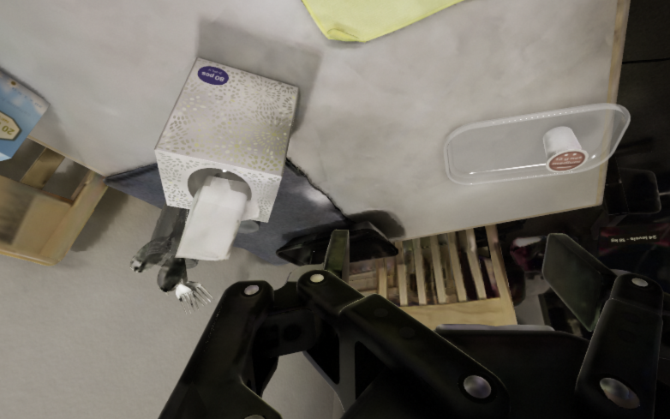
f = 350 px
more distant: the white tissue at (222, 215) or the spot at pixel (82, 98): The spot at pixel (82, 98)
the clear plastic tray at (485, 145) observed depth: 46.9 cm
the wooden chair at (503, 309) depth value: 96.7 cm
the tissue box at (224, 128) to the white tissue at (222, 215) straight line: 8.7 cm
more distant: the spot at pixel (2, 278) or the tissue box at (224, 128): The spot at pixel (2, 278)
